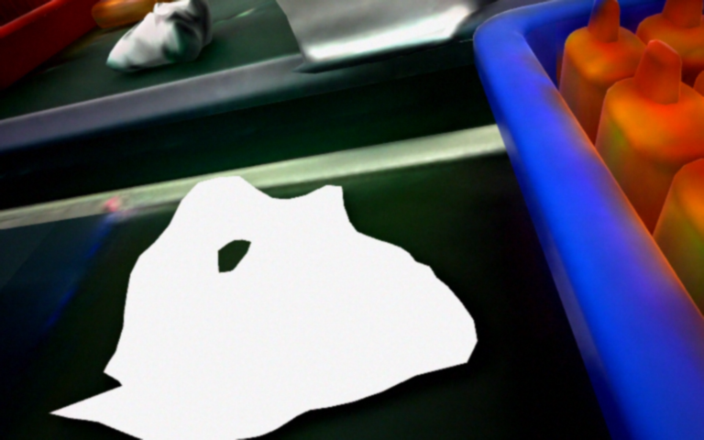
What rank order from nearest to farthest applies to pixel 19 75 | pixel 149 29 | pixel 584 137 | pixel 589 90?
pixel 584 137, pixel 589 90, pixel 149 29, pixel 19 75

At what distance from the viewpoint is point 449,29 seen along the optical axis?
7.83 inches

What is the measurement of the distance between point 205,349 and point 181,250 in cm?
7.7

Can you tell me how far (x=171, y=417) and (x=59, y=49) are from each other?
0.403 meters

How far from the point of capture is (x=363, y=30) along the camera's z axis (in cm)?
20.8

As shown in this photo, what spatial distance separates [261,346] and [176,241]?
11.1cm

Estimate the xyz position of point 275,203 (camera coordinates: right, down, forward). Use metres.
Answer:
(-0.046, -0.010, 0.247)

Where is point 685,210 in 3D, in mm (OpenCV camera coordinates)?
(74, -2, 92)

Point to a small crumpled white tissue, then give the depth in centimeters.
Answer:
(171,38), 26.7 centimeters

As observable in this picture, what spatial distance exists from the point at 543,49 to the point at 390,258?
11.0cm

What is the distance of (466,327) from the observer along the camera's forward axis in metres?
0.153

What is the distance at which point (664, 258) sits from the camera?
0.255 ft

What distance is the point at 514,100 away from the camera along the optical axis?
0.412 ft

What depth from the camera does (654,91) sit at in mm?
114

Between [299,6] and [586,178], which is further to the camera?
[299,6]

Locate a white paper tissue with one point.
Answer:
[292,298]

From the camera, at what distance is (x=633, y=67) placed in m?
0.133

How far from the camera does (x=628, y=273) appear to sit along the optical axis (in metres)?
0.075

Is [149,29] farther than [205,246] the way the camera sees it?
Yes
